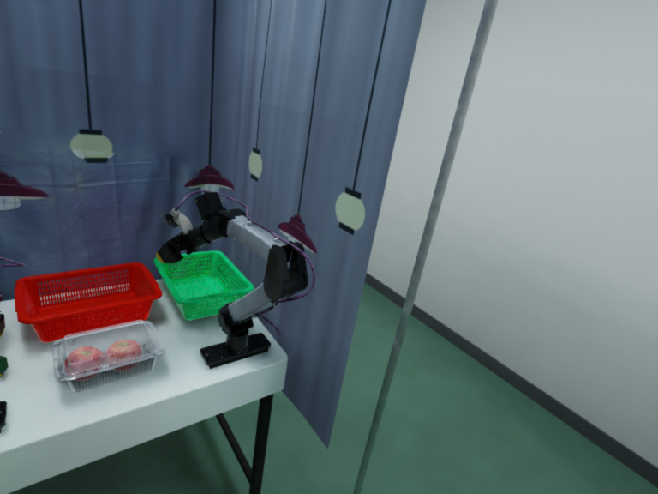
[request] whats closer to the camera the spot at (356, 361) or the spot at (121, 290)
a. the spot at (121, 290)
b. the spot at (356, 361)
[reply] a
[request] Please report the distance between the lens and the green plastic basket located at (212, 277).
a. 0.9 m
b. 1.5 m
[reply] b
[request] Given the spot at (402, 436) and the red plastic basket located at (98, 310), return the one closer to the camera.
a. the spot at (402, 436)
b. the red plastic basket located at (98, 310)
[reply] b
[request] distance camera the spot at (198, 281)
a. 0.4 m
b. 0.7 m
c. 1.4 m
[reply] c
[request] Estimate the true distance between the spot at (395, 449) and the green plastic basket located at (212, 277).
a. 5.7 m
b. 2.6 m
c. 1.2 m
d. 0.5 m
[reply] c
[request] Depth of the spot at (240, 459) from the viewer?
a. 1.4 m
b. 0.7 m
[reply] a
